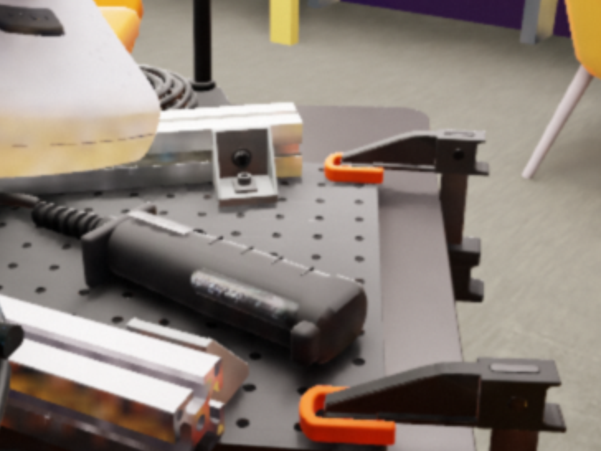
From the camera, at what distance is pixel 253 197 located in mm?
573

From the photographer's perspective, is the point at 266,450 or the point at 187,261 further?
the point at 187,261

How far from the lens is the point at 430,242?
0.564 metres

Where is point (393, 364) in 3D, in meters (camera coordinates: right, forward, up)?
(0.046, 0.449, -0.069)

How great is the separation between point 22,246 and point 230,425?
212 millimetres

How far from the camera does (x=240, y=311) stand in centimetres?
43.3

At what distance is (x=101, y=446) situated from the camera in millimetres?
353

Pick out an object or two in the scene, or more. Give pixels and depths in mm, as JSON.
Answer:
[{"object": "black handheld controller", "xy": [253, 294], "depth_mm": 424}]

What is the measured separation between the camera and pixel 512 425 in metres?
0.372

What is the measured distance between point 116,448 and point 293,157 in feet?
0.980

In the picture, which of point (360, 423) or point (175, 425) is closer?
point (175, 425)

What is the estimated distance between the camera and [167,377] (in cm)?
36.1

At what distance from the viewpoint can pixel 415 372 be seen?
0.373 m

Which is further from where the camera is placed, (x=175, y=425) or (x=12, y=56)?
(x=175, y=425)

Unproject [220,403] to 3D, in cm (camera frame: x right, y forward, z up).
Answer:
(-3.3, 37.0, -7.5)

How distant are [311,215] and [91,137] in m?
0.364

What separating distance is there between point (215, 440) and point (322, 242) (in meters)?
0.192

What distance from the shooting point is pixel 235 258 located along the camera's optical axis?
447mm
